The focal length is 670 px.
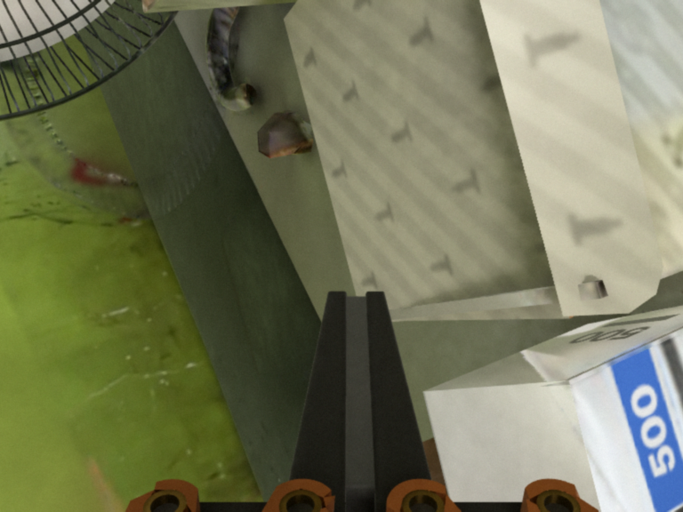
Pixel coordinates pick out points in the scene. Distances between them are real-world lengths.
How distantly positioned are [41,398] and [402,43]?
0.827m

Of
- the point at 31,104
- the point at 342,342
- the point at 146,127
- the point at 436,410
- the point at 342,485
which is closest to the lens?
the point at 342,485

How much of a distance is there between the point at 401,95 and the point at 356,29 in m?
0.031

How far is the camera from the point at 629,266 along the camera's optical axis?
152mm

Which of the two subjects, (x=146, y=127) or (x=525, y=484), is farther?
(x=146, y=127)

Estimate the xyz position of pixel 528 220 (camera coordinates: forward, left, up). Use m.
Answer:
(0.174, -0.048, 0.009)

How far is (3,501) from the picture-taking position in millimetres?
794

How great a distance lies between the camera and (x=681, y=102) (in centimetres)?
17.5

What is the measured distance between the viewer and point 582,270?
16.0 centimetres

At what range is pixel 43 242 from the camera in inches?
39.73

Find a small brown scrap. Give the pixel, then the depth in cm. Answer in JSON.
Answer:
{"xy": [272, 137], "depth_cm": 46.9}

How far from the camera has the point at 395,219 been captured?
231mm

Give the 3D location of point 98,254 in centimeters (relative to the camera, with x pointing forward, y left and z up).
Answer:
(102.0, 36.7, 0.2)

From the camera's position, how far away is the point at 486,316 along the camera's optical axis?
0.201 metres

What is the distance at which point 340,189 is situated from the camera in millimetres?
262

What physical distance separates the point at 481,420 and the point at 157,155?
808 mm

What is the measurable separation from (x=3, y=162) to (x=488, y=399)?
1061 millimetres

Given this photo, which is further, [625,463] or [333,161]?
[333,161]
